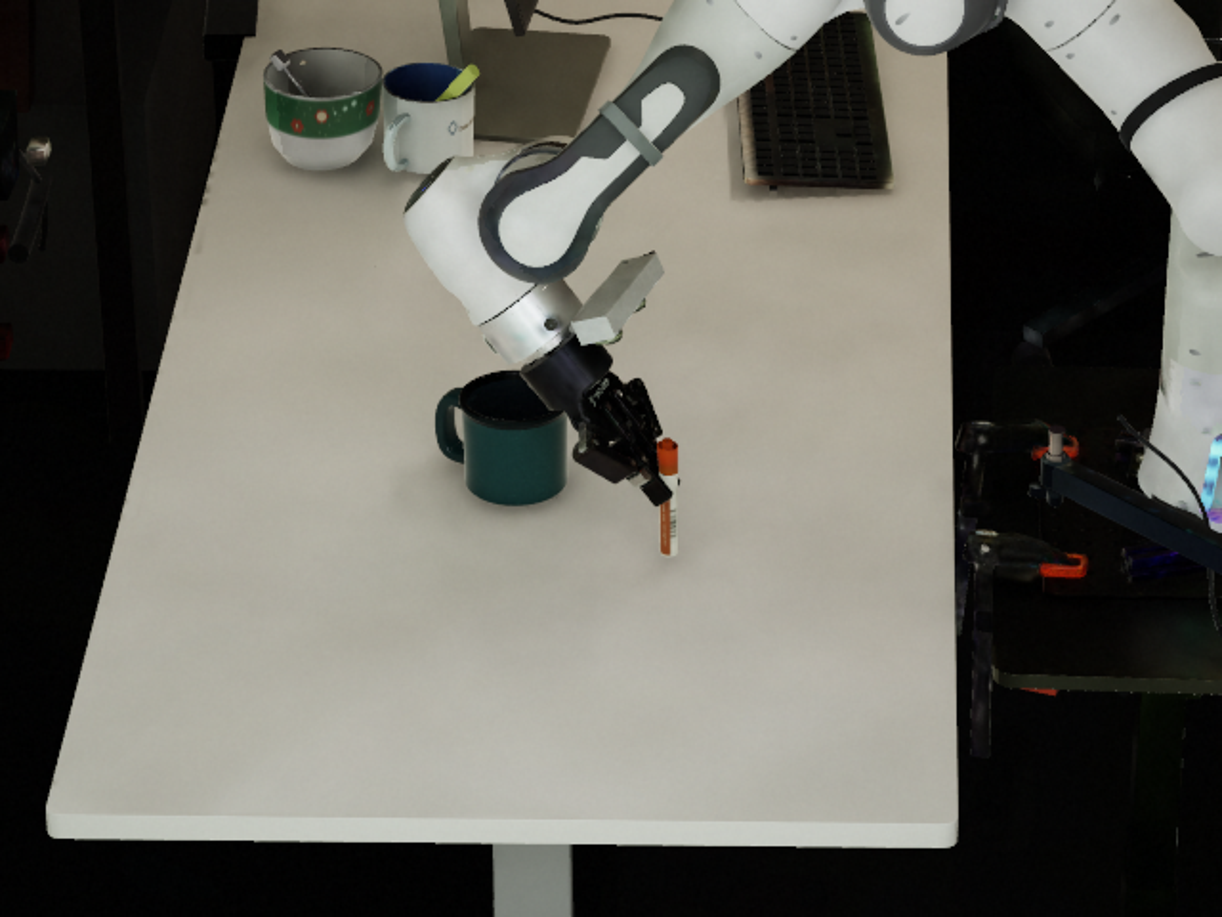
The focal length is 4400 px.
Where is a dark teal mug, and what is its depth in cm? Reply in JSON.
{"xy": [512, 472], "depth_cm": 415.3}
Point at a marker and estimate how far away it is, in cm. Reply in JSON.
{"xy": [669, 532], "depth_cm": 405.2}
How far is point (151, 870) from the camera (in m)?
5.120
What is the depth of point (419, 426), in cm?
431.1
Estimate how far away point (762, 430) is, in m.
4.301
